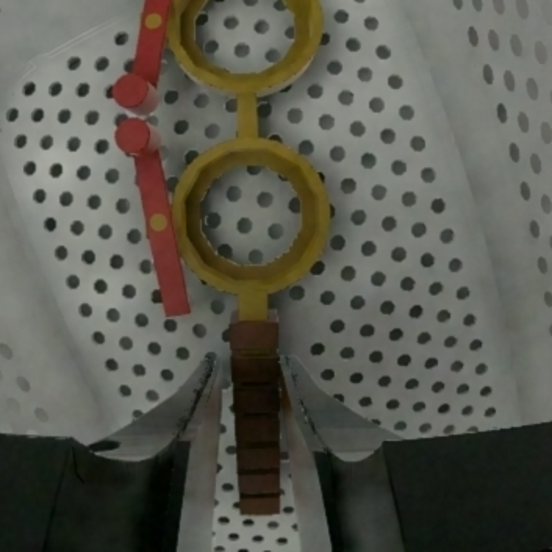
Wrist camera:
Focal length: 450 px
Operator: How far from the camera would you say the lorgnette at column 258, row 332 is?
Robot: It's 5.3 inches away.
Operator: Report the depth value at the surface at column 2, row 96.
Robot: The depth is 5.4 inches.
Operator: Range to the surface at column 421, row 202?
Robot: Around 6.0 inches.
